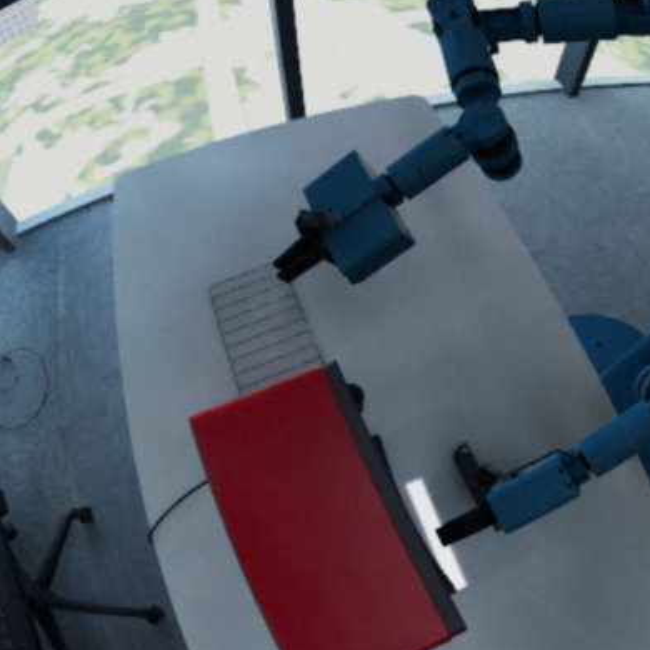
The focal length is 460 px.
what is distance of the toaster oven @ column 320, row 595 to the camera
Answer in cm. No need to be exact. approx. 40 centimeters
Is pixel column 179, row 330 nearer to the point the photo was taken from than pixel column 120, row 465? True or false? true
What's the camera depth reading for pixel column 500, row 577, in cm? No need to be exact. approx. 56 centimeters
What distance is there between the toaster oven @ column 320, row 595 and pixel column 370, row 195, in cm? No need to be exact. approx. 43 centimeters
